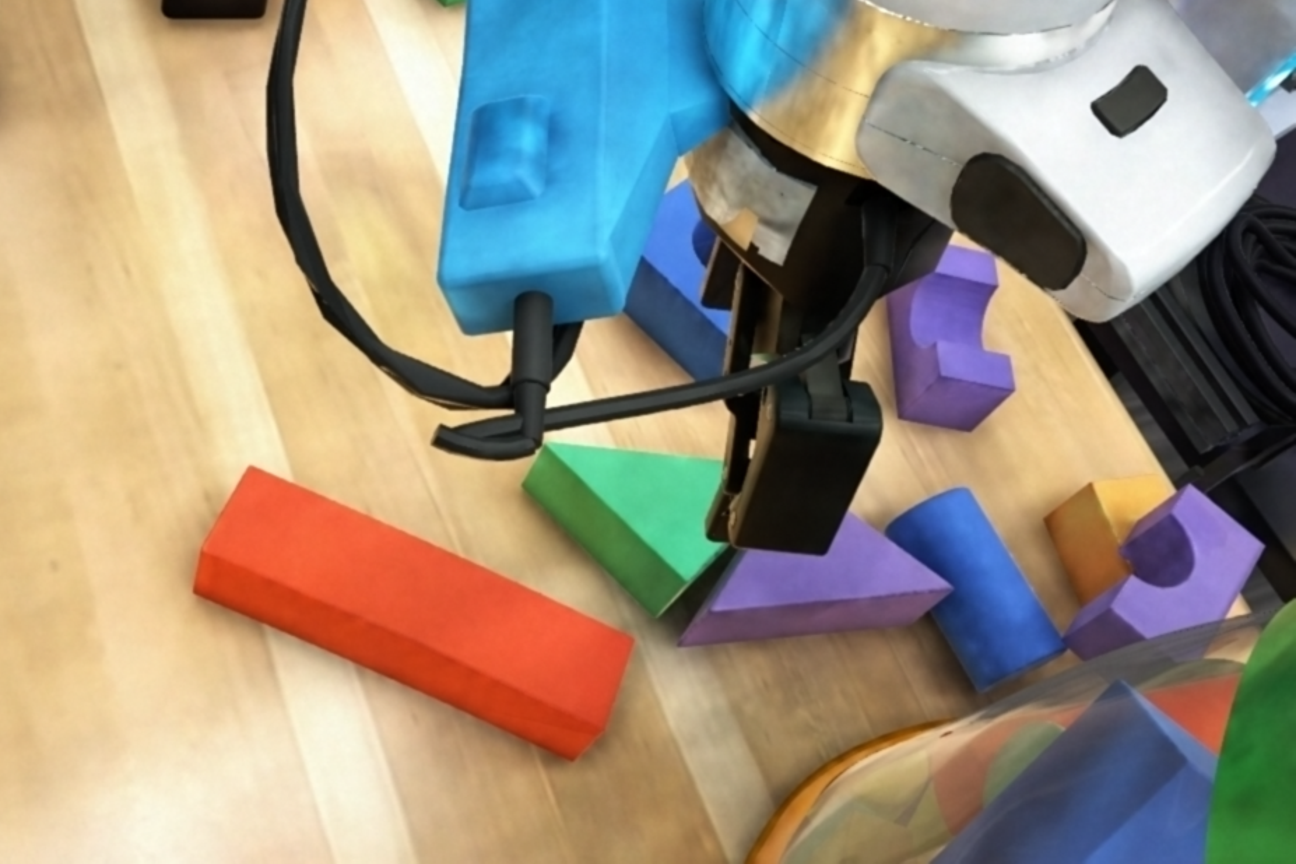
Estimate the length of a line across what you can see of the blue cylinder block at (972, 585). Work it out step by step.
Real span ≈ 7.6 cm
Opposite edges: (922, 502), (1026, 674)
Apparent span = √((1026 - 922)² + (674 - 502)²) = 201 px
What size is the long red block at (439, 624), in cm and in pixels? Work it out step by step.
Real span ≈ 14.9 cm
Opposite edges: (214, 524), (613, 702)
Apparent span = √((613 - 214)² + (702 - 524)²) = 437 px
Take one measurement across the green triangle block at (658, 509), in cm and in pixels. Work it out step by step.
Real span ≈ 6.2 cm
Opposite edges: (595, 446), (711, 562)
Apparent span = √((711 - 595)² + (562 - 446)²) = 164 px
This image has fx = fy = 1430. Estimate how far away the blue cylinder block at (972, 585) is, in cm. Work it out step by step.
Distance from the camera = focal length · real span / apparent span = 1430 · 7.6 / 201 = 54.1 cm
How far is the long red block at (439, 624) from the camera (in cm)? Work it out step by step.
Distance from the camera = focal length · real span / apparent span = 1430 · 14.9 / 437 = 48.8 cm
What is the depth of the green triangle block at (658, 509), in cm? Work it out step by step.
Distance from the camera = focal length · real span / apparent span = 1430 · 6.2 / 164 = 54.1 cm
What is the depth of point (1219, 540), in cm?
55.9
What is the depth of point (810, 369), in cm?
36.8
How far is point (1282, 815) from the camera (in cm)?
26.5
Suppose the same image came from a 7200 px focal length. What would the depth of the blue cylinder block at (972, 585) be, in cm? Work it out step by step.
Distance from the camera = focal length · real span / apparent span = 7200 · 7.6 / 201 = 272.2 cm
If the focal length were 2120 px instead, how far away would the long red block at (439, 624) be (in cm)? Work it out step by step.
Distance from the camera = focal length · real span / apparent span = 2120 · 14.9 / 437 = 72.3 cm
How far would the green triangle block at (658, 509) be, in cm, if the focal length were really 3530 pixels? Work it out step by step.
Distance from the camera = focal length · real span / apparent span = 3530 · 6.2 / 164 = 133.5 cm
